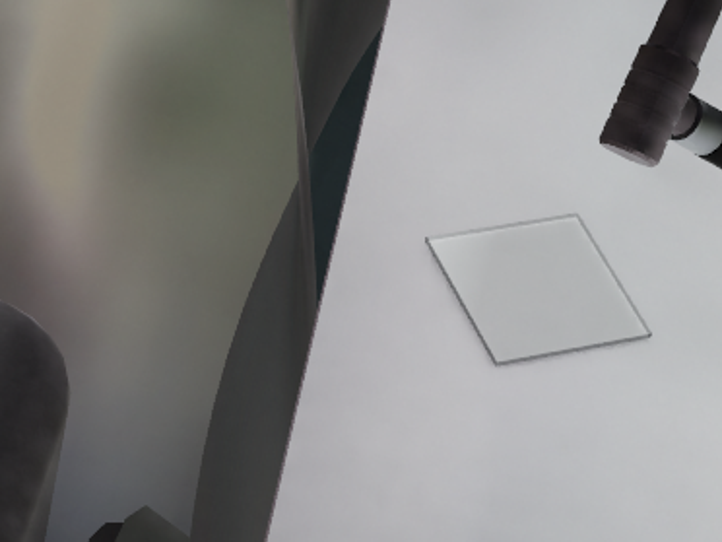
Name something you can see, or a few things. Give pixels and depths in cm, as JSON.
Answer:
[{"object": "small clear panel", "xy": [573, 294], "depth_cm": 71.5}]

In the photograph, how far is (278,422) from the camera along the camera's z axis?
0.932 m

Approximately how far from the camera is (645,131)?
0.417 meters

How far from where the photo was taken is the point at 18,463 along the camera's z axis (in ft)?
4.143

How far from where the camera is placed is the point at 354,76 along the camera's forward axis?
3.963ft

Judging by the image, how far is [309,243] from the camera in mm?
768

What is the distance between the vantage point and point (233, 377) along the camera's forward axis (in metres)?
1.093

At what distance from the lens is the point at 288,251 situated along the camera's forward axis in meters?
1.002
